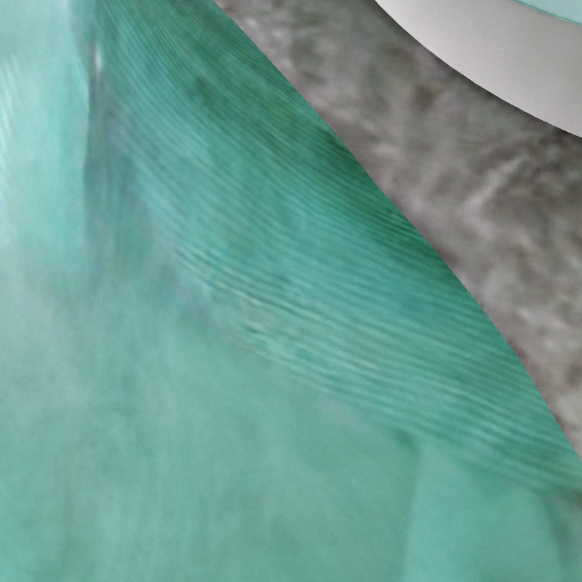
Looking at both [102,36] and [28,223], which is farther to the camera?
[102,36]

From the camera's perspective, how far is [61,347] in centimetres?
55.8

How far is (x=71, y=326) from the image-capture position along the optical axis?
1.859ft

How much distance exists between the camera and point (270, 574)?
1.874ft

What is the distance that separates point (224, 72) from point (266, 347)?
0.096 metres

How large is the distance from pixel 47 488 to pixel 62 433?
1.5 centimetres

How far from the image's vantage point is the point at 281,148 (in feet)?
2.181

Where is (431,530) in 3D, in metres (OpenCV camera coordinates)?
(0.033, 0.055, 0.592)

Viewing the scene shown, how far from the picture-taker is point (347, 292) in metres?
0.636

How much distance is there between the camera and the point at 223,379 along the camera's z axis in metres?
0.598

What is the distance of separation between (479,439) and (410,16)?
0.421ft

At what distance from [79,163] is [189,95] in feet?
0.224

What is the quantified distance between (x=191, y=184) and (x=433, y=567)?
0.115 metres

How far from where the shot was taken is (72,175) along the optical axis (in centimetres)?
58.4

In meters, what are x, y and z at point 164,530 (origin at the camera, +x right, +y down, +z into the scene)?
(-0.028, 0.053, 0.568)

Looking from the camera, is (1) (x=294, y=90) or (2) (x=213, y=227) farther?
(1) (x=294, y=90)

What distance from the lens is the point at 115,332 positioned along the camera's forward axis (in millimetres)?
584

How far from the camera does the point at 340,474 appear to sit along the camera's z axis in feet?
1.948

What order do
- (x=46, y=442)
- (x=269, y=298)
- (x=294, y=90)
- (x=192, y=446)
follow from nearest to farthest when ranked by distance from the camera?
(x=46, y=442), (x=192, y=446), (x=269, y=298), (x=294, y=90)

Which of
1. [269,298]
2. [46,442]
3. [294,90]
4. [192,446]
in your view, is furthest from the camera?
[294,90]

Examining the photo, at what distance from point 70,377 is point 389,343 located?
102 millimetres

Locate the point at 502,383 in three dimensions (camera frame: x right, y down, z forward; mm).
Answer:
(52, 23, 634)

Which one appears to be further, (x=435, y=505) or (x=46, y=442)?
(x=435, y=505)
